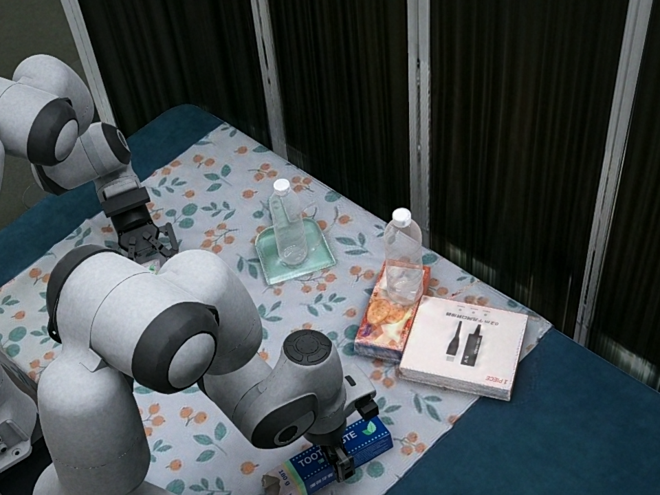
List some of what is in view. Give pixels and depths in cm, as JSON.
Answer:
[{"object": "clear bottle", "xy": [287, 219], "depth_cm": 188.7}, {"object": "white box", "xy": [474, 365], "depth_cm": 177.8}]

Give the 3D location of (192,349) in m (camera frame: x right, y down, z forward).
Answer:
(-0.144, 0.107, 1.066)

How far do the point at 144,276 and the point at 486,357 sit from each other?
842mm

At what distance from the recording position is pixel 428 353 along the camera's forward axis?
1.80 m

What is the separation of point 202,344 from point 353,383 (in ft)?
1.73

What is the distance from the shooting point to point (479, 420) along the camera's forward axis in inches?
68.89

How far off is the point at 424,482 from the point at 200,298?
69.7 centimetres

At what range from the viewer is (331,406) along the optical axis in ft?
4.93

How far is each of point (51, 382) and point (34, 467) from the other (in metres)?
0.82

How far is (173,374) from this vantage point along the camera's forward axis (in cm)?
106.4

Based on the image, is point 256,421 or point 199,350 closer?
point 199,350

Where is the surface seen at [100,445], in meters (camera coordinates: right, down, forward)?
(-0.252, 0.217, 1.115)

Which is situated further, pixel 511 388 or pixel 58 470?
pixel 511 388

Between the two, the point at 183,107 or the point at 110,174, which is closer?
the point at 110,174

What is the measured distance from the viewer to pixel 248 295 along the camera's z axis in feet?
4.07

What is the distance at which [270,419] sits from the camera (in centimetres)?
141.5

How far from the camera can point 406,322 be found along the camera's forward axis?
6.070 ft

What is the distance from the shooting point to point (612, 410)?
1.74 metres
